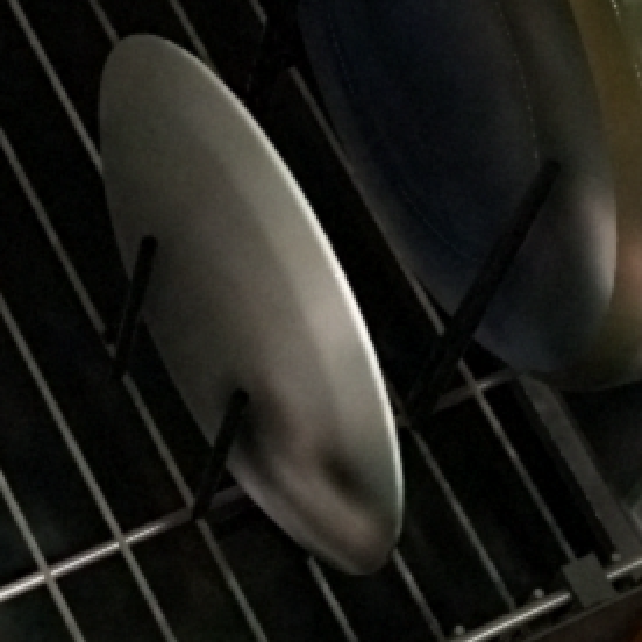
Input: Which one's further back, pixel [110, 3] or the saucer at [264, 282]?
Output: pixel [110, 3]
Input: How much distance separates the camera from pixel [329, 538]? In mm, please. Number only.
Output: 712
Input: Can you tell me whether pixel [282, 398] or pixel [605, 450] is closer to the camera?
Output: pixel [282, 398]
